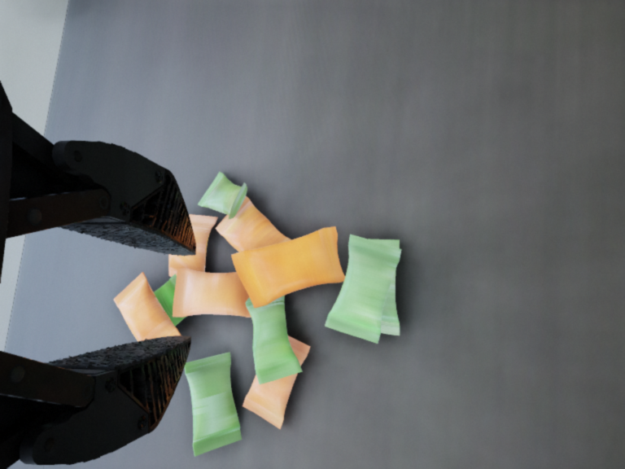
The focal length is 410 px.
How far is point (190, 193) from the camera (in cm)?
26.1
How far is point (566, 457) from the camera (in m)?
0.177
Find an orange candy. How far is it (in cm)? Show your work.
Location: (210, 300)
Opposite edges: (211, 272), (211, 314)
Size in pixels = 314 - 272 = 42 px
True size ≈ 2.3 cm
Distance from the camera = focal length * true size / size in pixels = 410 * 2.3 / 42 = 22.5 cm
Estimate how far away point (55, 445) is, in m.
0.103
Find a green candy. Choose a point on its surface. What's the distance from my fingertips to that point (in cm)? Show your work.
Where the fingertips would meet: pixel (185, 295), depth ≈ 20.1 cm
Green candy: pixel (220, 424), depth ≈ 21.8 cm
Forward = object depth - fingertip depth = 21.8 - 20.1 = 1.7 cm
Right of the fingertips ≈ 1.3 cm
Down from the fingertips ≈ 7.1 cm
Distance = sqrt(forward^2 + right^2 + down^2) = sqrt(1.7^2 + 1.3^2 + 7.1^2) = 7.4 cm
